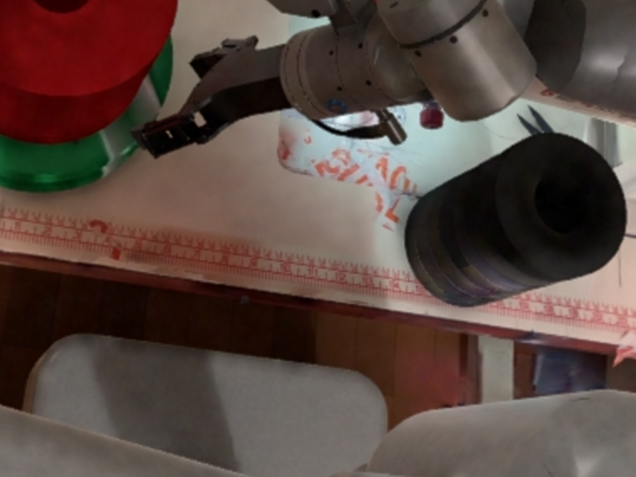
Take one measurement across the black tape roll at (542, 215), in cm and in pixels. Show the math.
Real size ≈ 11.0 cm
Edge pixels: (492, 156), (536, 288)
Size in pixels = sqrt((536 - 492)^2 + (288 - 156)^2) = 139 px
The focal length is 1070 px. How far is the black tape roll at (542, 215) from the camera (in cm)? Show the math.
Distance = focal length * real size / size in pixels = 1070 * 11.0 / 139 = 84.7 cm
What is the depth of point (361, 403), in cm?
144.3
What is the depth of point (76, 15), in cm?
75.5
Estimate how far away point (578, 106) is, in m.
0.866
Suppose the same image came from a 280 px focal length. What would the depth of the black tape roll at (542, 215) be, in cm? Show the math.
Distance = focal length * real size / size in pixels = 280 * 11.0 / 139 = 22.2 cm
